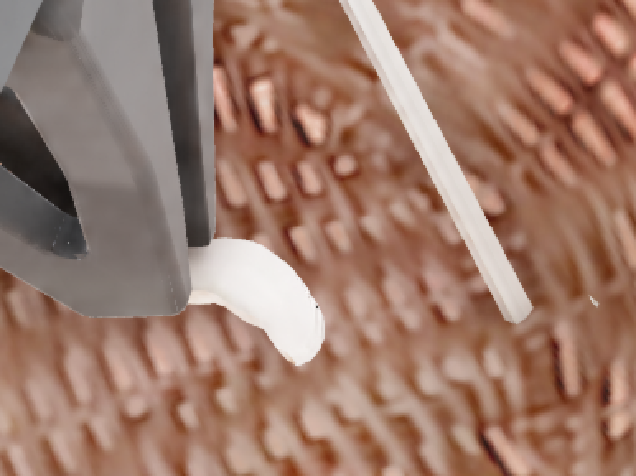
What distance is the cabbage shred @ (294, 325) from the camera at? around 0.408 m
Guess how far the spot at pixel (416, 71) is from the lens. around 0.469 m
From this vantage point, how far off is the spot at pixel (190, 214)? around 0.414 m
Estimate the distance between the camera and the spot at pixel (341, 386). around 0.442 m
